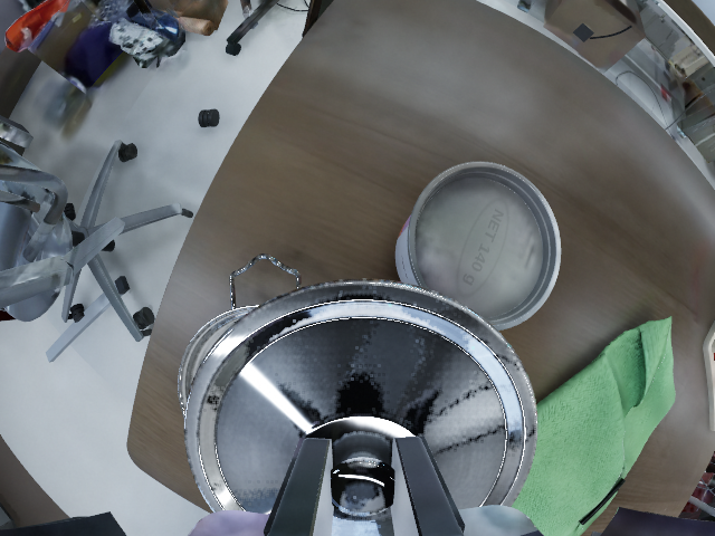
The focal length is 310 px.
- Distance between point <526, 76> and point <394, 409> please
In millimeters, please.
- My estimate is 231 millimeters.
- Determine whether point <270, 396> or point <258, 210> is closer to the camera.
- I'd say point <270, 396>.
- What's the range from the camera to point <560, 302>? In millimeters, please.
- 164 millimeters, roughly.
